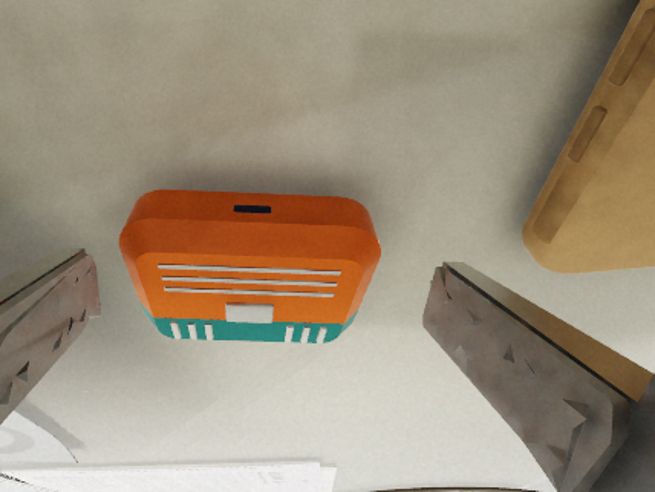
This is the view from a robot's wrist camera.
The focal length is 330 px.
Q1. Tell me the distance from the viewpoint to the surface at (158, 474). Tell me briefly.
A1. The surface at (158, 474) sits 266 mm from the camera.

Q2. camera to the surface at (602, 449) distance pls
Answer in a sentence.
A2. The picture puts the surface at (602, 449) at a depth of 41 mm.

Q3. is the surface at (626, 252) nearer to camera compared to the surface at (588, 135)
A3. no

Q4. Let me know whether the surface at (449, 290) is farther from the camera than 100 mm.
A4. no

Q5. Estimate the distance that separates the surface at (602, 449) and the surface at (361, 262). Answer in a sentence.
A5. In the real scene, the surface at (602, 449) and the surface at (361, 262) are separated by 43 mm, point to point.

